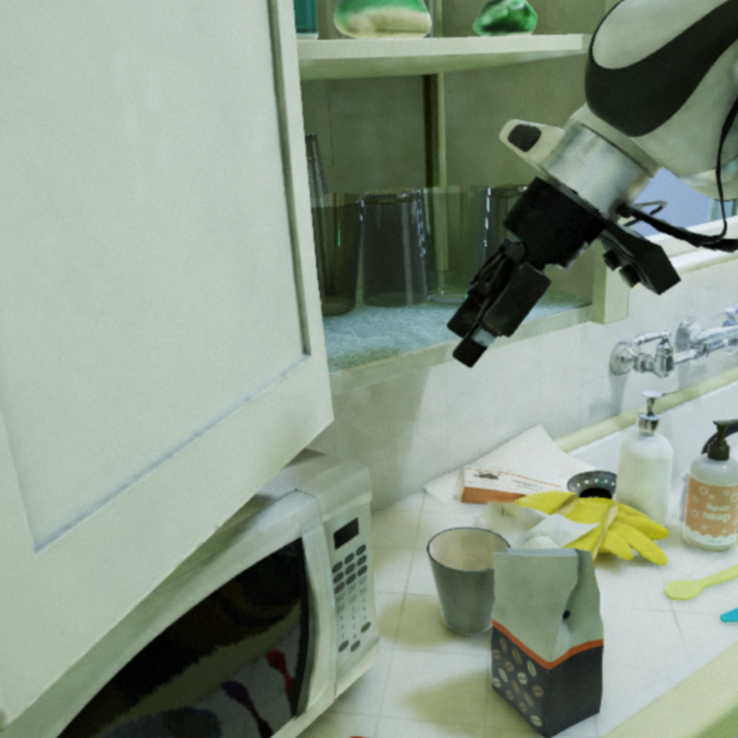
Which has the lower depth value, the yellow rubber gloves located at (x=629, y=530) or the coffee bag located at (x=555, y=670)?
The coffee bag is closer to the camera.

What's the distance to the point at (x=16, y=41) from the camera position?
Around 0.33 m.

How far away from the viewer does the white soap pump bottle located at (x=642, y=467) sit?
That's 1.07 m.

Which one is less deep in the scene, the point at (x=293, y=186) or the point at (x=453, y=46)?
The point at (x=293, y=186), it seems.

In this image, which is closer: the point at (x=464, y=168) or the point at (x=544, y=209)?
The point at (x=544, y=209), I think.

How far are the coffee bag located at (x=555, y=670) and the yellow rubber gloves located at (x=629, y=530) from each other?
~0.36 m

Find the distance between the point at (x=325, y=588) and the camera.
Estimated at 0.71 m.

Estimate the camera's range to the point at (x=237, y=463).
0.52 m or so.

